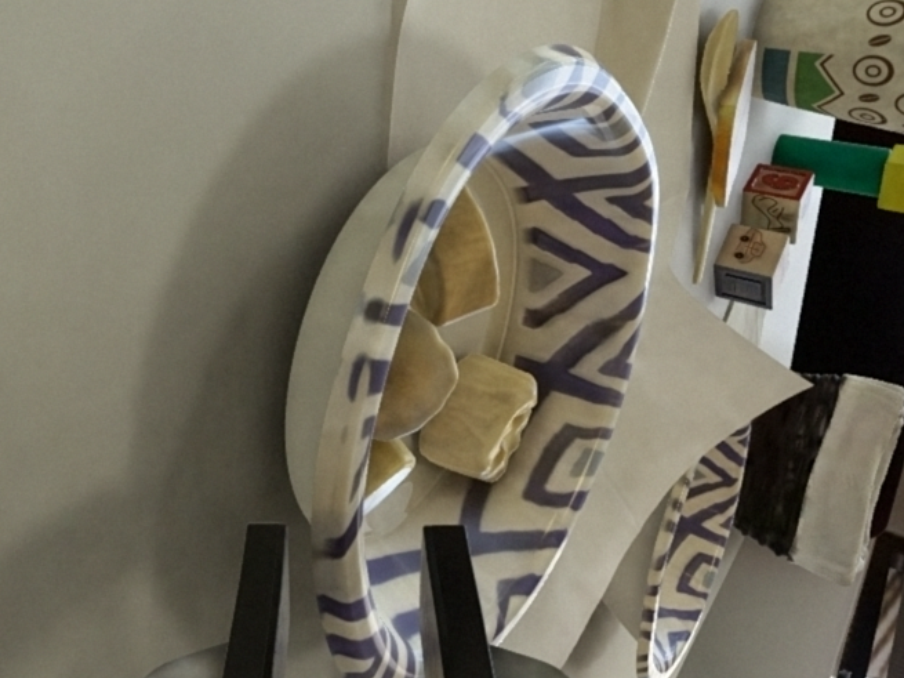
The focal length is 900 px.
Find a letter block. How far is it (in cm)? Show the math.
Location: (758, 278)
Edges: (741, 303), (760, 229)
Apparent size = sqrt((760 - 741)^2 + (303 - 229)^2) = 76 px
True size: about 4.2 cm
Distance from the camera = focal length * true size / apparent size = 900 * 4.2 / 76 = 49.7 cm
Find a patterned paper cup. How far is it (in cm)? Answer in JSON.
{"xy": [842, 61], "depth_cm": 42.4}
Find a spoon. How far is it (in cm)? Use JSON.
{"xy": [722, 55], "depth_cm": 40.2}
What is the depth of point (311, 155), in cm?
18.7
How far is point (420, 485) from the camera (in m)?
0.248
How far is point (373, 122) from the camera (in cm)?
20.3
